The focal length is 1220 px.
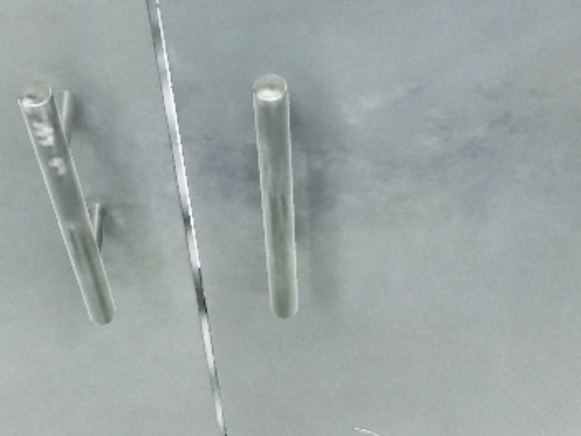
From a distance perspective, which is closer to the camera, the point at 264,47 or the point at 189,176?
the point at 264,47

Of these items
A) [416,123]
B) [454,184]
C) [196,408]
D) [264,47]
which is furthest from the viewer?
[196,408]

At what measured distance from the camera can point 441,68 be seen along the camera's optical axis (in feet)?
1.47

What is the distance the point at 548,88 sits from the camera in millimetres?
458

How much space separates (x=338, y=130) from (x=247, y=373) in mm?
221

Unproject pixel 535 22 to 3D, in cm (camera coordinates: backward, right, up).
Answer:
(-42.6, 8.6, 6.9)

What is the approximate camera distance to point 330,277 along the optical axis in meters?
0.57

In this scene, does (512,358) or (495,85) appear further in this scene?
(512,358)

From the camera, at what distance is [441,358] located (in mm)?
650

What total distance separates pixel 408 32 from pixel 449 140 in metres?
0.07

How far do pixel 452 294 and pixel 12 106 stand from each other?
23.9 centimetres

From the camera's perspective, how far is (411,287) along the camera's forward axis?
1.916 ft

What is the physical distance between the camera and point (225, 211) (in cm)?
52.3

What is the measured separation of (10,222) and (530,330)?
0.882 feet

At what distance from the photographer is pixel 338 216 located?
52.9 centimetres

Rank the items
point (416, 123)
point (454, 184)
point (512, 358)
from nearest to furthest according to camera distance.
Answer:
point (416, 123), point (454, 184), point (512, 358)

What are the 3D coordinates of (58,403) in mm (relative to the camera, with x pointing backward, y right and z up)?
(-683, -129, -103)

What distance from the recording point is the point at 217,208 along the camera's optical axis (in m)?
0.52

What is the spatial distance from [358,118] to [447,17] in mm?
64

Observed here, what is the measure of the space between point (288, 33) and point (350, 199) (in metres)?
0.11

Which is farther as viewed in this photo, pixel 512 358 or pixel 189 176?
pixel 512 358

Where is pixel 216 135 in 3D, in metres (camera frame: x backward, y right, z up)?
(-0.477, -0.029, 0.032)

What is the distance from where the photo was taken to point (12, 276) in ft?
1.85
